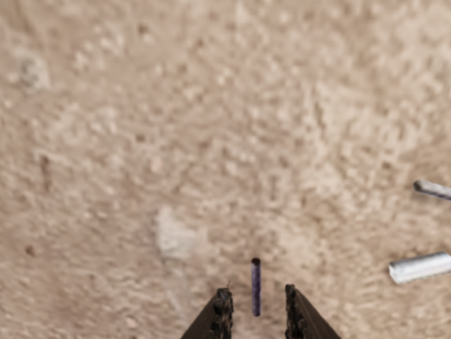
[request] The small grey rod at [441, 193] — how much sideways and how much up or down to line up?
[1] 6.5 cm left, 4.2 cm down
[2] 6.5 cm right, 4.2 cm down
[3] 6.5 cm left, 4.2 cm up
[4] 6.5 cm right, 4.2 cm up
[reply] [4] 6.5 cm right, 4.2 cm up
[request] Am I to the right of the spot at pixel [403, 263], meaning I should slide left?
[1] Yes
[2] No
[reply] [2] No
[request] Operator check: the spot at pixel [447, 194] left or right of TCP?
[1] left
[2] right
[reply] [2] right
[request] For the spot at pixel [427, 257], what's the left/right correction for the gripper?
[1] 6.8 cm right
[2] 6.8 cm left
[reply] [1] 6.8 cm right
